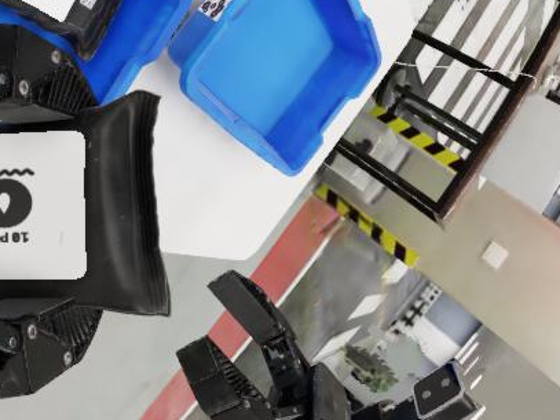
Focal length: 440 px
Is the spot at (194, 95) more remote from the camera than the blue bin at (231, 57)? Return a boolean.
False
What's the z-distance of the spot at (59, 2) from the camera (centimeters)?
Approximately 27.8 centimeters
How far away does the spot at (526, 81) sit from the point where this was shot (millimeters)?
Approximately 1237 millimeters
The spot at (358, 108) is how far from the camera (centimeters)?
Approximately 86.1 centimeters
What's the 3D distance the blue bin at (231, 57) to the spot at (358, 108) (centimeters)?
Approximately 41.1 centimeters
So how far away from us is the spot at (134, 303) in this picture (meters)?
Approximately 0.149 meters
